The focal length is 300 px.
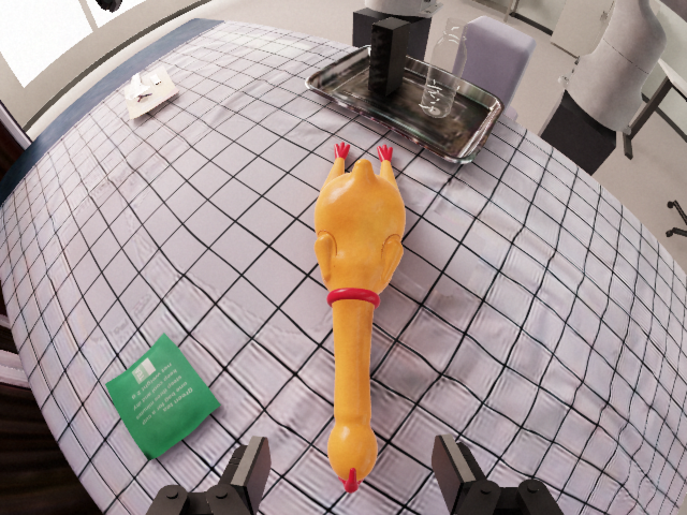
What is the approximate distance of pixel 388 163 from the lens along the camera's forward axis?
30.4cm

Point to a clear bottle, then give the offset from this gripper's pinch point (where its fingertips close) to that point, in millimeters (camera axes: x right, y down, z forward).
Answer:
[448,71], offset (115, -307, 154)

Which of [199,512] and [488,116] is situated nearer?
[199,512]

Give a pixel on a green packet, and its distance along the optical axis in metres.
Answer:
(157,392), 0.210 metres

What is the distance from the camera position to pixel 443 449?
10.9cm

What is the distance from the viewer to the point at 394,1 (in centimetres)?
47.4

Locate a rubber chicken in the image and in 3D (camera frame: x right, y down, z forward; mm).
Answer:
[362, 237], at (14, -15, 220)

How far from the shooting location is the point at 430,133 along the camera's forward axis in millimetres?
342

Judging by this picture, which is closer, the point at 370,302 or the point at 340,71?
the point at 370,302

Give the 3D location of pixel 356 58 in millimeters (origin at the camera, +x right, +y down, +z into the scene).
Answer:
(21, -319, 407)

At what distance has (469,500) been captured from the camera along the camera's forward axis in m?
0.075

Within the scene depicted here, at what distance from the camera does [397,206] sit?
229 mm

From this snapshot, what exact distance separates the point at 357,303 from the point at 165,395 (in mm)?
186

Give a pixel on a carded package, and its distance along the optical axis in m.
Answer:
(140, 91), 0.374 m

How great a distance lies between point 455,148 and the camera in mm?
333

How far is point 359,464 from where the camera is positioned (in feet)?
0.530

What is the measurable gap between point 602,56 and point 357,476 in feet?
2.222

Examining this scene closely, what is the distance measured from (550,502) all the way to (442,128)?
0.386 m

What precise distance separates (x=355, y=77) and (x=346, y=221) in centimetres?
29.9

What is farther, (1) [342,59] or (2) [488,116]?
(1) [342,59]

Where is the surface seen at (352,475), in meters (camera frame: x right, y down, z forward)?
(0.006, 0.141, 0.158)

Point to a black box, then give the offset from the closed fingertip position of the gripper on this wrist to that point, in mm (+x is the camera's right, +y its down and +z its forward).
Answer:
(381, 48), offset (43, -354, 181)
